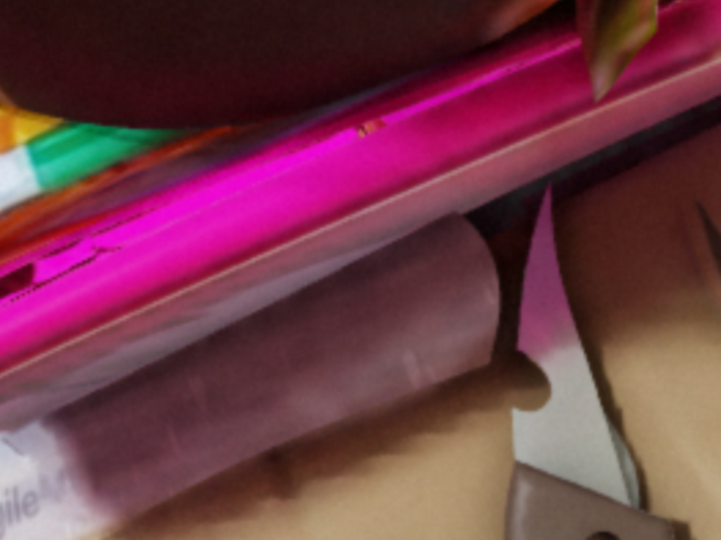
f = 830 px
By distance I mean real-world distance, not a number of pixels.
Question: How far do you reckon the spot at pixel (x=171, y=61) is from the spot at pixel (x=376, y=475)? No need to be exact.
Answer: Roughly 11 cm.

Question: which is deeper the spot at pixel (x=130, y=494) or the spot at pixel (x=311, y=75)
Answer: Farther: the spot at pixel (x=130, y=494)

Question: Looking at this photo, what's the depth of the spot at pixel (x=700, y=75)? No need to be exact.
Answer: Somewhere near 17 cm.

